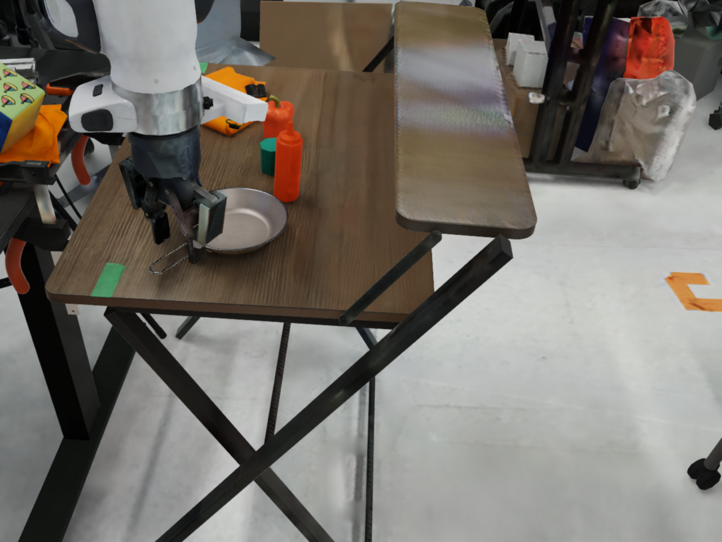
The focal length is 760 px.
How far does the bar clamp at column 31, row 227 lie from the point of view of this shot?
1036 millimetres

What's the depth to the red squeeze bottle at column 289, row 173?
999 millimetres

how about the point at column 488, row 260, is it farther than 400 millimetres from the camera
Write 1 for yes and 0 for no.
1

